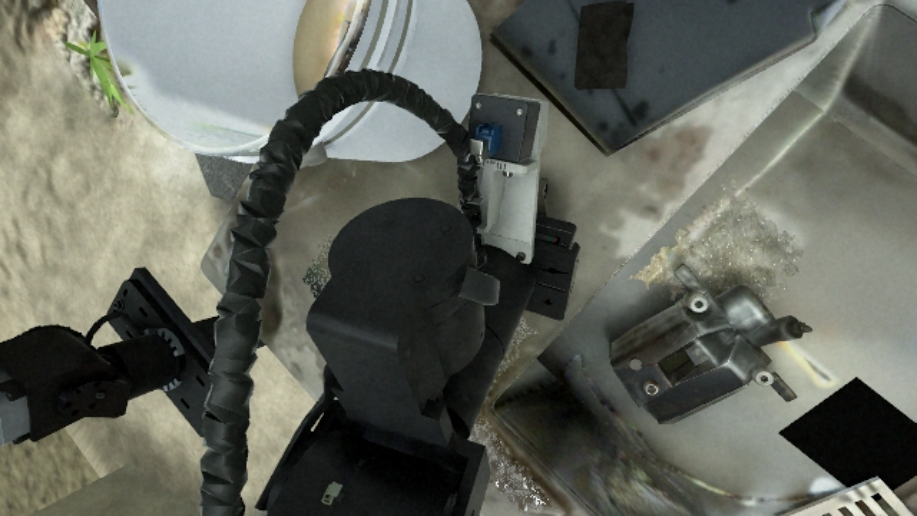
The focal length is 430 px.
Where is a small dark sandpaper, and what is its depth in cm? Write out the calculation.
Position in the image: (598, 36)
Edge pixels: (577, 42), (625, 47)
Apparent span = √((625 − 577)² + (47 − 42)²) = 48 px
Real span ≈ 3.4 cm
Depth = focal length × real span / apparent span = 430 × 3.4 / 48 = 30.5 cm
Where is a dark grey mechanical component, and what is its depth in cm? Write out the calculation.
Position in the image: (688, 334)
Edge pixels: (668, 424), (753, 292)
Apparent span = √((753 − 668)² + (424 − 292)²) = 157 px
Real span ≈ 15.5 cm
Depth = focal length × real span / apparent span = 430 × 15.5 / 157 = 42.5 cm
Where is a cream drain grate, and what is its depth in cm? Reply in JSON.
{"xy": [837, 498], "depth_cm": 42.7}
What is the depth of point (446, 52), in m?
0.285
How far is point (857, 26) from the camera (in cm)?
29.8
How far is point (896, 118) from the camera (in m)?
0.352
